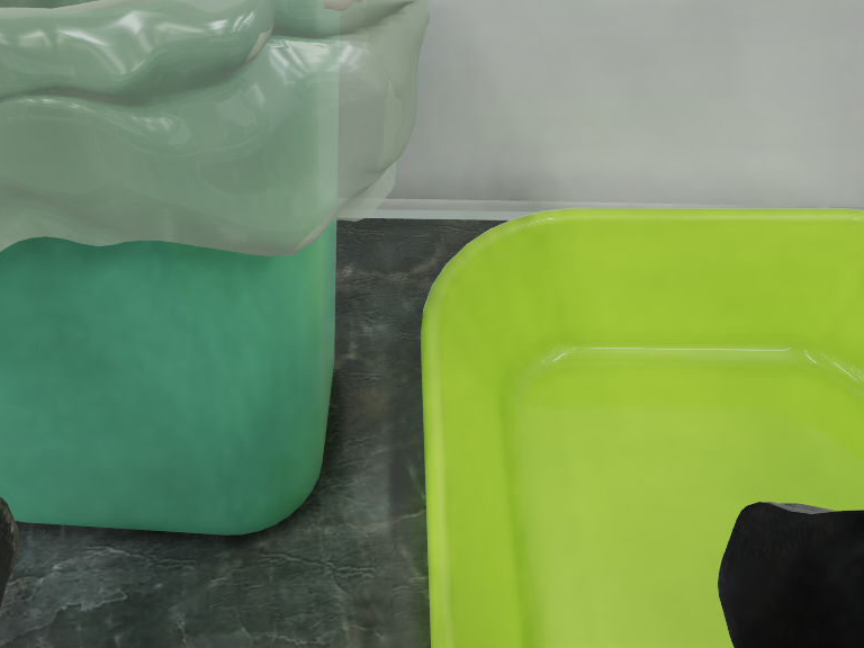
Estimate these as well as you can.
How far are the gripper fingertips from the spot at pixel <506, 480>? That's about 32.9cm.
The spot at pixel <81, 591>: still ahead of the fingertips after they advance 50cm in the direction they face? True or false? false
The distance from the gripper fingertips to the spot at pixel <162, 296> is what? 18.0cm away.
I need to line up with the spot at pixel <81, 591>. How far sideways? That's 12.2cm left.
